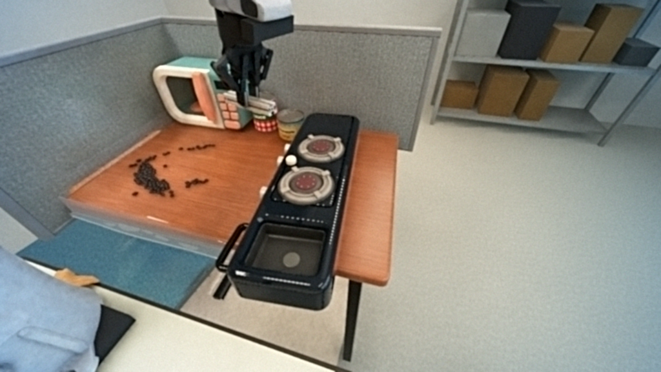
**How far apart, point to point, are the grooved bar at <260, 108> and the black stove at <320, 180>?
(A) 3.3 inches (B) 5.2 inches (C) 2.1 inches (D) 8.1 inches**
D

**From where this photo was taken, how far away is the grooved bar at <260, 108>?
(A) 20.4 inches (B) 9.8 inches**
A

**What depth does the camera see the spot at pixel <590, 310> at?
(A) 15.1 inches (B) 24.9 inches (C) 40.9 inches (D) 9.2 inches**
C

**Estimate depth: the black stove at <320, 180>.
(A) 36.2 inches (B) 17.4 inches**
B

